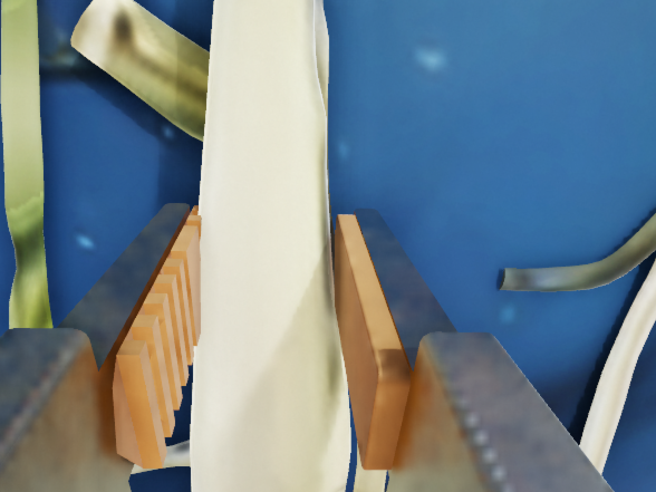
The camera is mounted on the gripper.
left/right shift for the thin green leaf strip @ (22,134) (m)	left by 0.05
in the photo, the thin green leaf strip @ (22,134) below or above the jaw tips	above
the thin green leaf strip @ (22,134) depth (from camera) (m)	0.09
